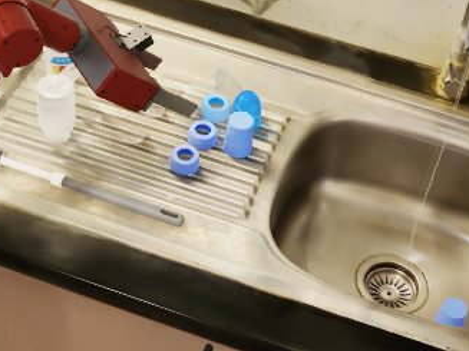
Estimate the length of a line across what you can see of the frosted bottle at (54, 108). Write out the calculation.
Real size ≈ 5.2 cm
Edge pixels: (37, 108), (74, 108)
Apparent size = 74 - 37 = 37 px
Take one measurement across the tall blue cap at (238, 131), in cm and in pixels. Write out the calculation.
Real size ≈ 7.0 cm
Edge pixels: (237, 158), (240, 112)
Apparent size = √((240 - 237)² + (158 - 112)²) = 46 px
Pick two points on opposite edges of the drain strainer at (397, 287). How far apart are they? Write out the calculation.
Real size ≈ 8.2 cm
Edge pixels: (364, 287), (415, 287)
Apparent size = 415 - 364 = 51 px
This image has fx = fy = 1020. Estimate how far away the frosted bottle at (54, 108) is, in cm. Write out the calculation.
Depth = focal length × real size / apparent size = 1020 × 5.2 / 37 = 143.4 cm
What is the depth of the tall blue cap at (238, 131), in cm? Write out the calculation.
Depth = focal length × real size / apparent size = 1020 × 7.0 / 46 = 155.2 cm
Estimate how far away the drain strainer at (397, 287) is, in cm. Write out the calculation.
Depth = focal length × real size / apparent size = 1020 × 8.2 / 51 = 164.0 cm
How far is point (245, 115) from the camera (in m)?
1.486
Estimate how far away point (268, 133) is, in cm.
154.8
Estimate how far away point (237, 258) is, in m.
1.376
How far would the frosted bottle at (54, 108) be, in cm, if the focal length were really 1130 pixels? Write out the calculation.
Depth = focal length × real size / apparent size = 1130 × 5.2 / 37 = 158.8 cm
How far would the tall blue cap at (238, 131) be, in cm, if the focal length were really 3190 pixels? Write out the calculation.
Depth = focal length × real size / apparent size = 3190 × 7.0 / 46 = 485.4 cm
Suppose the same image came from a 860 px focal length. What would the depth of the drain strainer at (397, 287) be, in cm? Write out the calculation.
Depth = focal length × real size / apparent size = 860 × 8.2 / 51 = 138.3 cm
